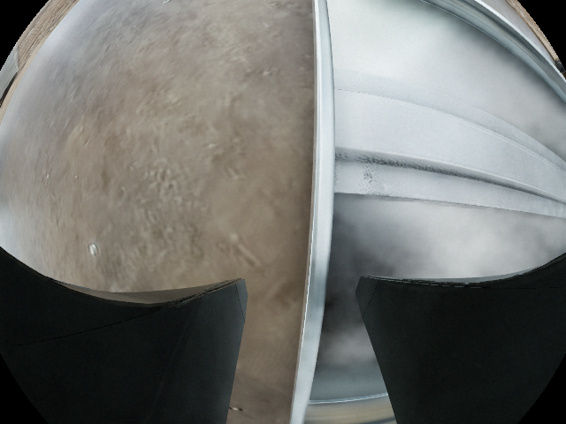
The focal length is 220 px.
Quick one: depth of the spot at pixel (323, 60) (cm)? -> Seen from the camera, the spot at pixel (323, 60) lies at a depth of 8.1cm.
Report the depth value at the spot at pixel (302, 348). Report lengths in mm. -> Measured from the camera, the spot at pixel (302, 348) is 78mm away.
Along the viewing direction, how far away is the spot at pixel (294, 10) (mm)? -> Relative to the camera, the spot at pixel (294, 10) sits at a depth of 124mm.
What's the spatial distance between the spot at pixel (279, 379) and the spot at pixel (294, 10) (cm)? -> Going straight from the spot at pixel (279, 379) to the spot at pixel (294, 10) covers 28.1cm.
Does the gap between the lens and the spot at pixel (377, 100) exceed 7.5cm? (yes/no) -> Yes.
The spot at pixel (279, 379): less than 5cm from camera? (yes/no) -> No.
